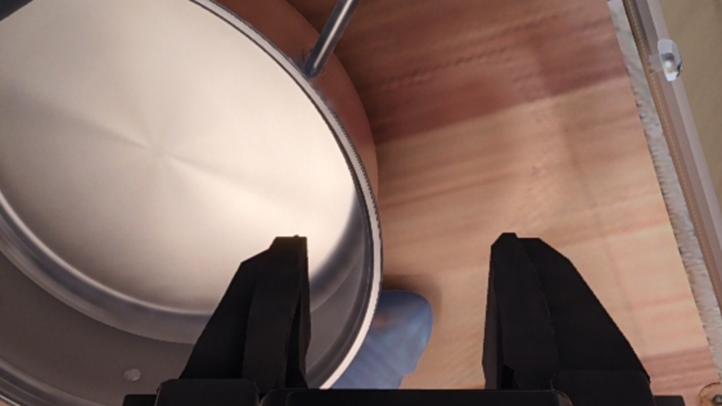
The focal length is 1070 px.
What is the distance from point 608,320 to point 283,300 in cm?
4.5

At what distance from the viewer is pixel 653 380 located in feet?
0.70

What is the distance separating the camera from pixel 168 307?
0.23 meters

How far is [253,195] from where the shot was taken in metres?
0.21

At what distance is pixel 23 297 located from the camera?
0.22 m

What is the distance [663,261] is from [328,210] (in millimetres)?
64

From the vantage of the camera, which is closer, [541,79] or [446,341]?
[541,79]

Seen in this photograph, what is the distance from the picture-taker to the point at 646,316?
204mm

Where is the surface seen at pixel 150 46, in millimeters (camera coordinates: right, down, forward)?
(-38, -28, 195)

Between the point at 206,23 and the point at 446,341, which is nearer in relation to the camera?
the point at 206,23

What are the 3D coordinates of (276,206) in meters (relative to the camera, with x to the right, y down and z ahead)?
(-0.016, 0.001, 0.208)

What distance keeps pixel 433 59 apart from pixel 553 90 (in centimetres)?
2.1

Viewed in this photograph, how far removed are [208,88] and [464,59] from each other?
0.05 metres

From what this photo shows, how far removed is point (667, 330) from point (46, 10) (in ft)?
0.43

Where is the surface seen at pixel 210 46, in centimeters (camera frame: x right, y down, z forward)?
(-2.7, -2.8, 19.2)

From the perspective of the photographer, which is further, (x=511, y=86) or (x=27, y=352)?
(x=27, y=352)

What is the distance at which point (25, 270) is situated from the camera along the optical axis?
0.23 metres

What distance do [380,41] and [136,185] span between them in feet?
0.20

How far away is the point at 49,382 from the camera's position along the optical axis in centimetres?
21.4

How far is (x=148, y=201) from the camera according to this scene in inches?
8.44

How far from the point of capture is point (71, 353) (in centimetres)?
22.0
